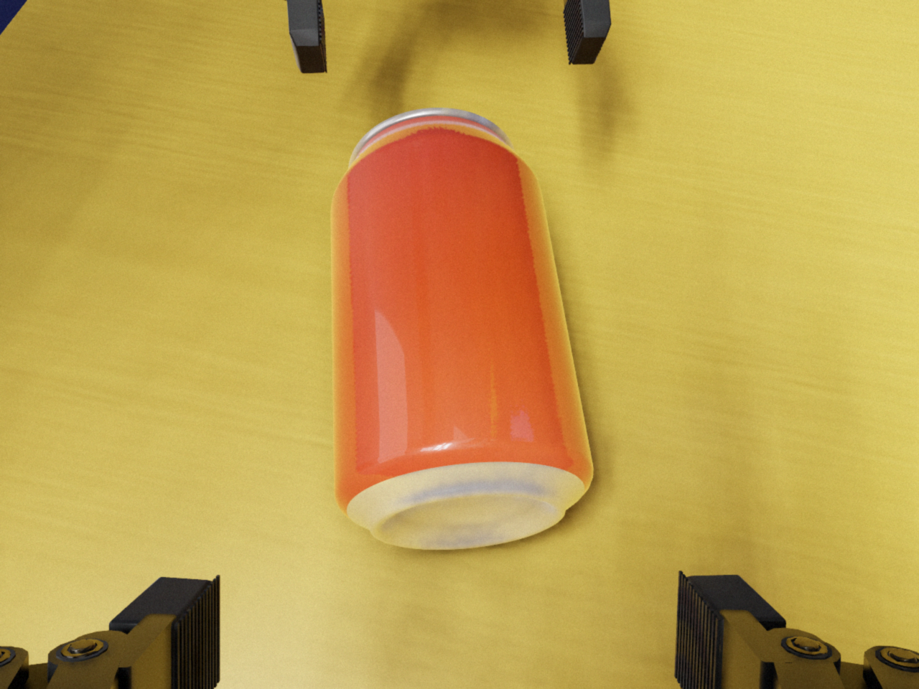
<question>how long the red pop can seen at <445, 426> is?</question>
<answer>about 0.12 m</answer>
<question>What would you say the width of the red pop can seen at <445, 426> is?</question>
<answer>about 0.06 m</answer>
